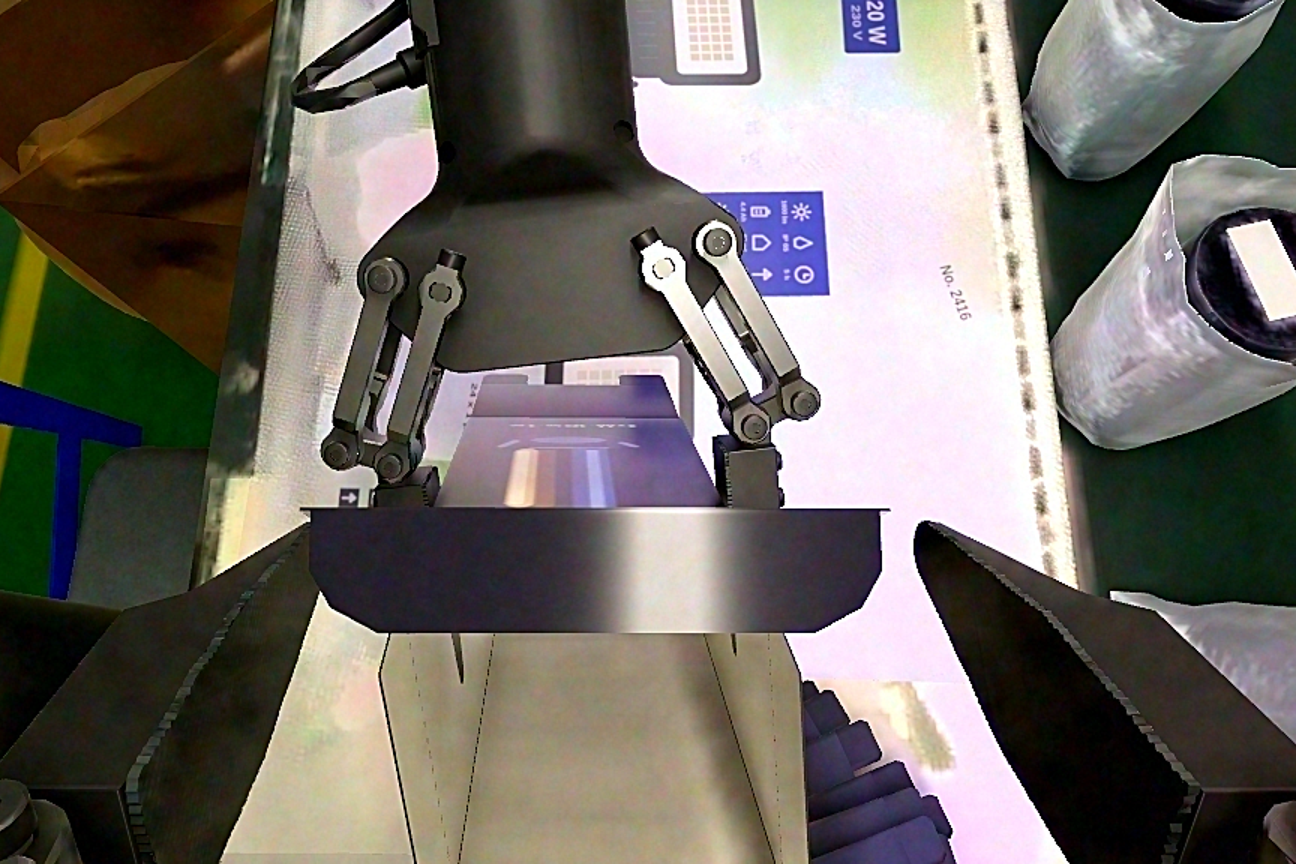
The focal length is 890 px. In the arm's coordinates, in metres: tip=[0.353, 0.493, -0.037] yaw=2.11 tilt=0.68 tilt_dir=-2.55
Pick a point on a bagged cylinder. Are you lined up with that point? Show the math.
Bagged cylinder: at (1205, 339)
Spot straight below the gripper: (619, 566)
Gap right in the image ≈ 0.225 m
Gap up in the image ≈ 0.101 m
Image right, in the arm's axes = (cos(yaw), sin(yaw)) = (cos(2.11), sin(2.11)) = (-0.513, 0.858)
Image up, in the arm's axes = (-sin(yaw), cos(yaw)) = (-0.858, -0.513)
Move = gap right · image right + gap up · image up = 0.225 · (-0.513, 0.858) + 0.101 · (-0.858, -0.513) = (-0.202, 0.141) m
New position = tip + move = (0.353, 0.493) + (-0.202, 0.141) = (0.151, 0.634) m
Length of the move = √((-0.202)² + 0.141²) = 0.246 m
Lined up (within 0.02 m)? 0.246 ≥ 0.02, so no
